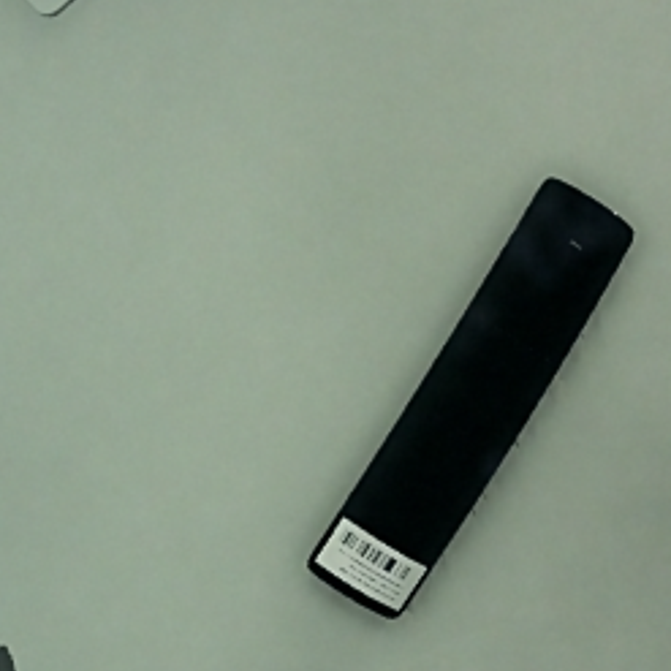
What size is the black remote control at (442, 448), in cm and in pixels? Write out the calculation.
Physical size ~ 14.7 cm
Edges: (350, 598), (597, 201)
Size in the image = sqrt((597 - 350)**2 + (598 - 201)**2) = 468 px
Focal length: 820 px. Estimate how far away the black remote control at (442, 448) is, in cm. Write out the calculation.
Distance from the camera = focal length * physical size / size in the image = 820 * 14.7 / 468 = 25.8 cm
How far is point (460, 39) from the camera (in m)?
0.266
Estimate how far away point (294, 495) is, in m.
0.263
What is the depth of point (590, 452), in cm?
25.7
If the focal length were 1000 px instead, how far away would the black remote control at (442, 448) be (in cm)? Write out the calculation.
Distance from the camera = focal length * physical size / size in the image = 1000 * 14.7 / 468 = 31.4 cm
